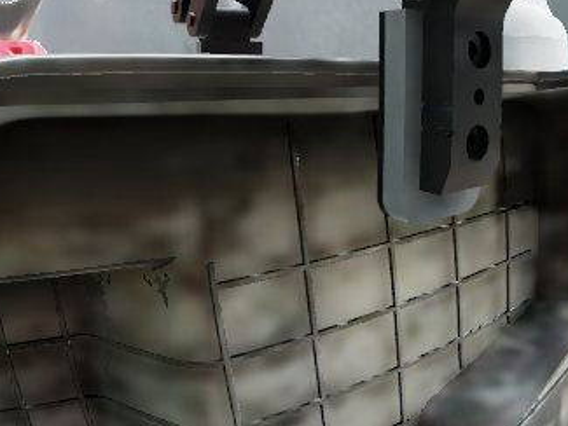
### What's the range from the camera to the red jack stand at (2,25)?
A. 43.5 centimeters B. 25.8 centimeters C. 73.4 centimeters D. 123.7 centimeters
A

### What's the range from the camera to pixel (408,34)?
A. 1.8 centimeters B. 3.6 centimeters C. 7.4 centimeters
C

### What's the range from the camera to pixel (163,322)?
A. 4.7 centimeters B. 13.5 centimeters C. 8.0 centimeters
B

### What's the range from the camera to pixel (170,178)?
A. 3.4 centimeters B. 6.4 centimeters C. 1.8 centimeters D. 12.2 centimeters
D

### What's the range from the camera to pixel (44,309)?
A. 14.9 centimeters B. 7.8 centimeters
A

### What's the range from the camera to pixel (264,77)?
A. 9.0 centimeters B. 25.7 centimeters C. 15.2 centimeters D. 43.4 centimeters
A

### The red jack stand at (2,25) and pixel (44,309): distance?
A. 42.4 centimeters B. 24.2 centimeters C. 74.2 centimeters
A

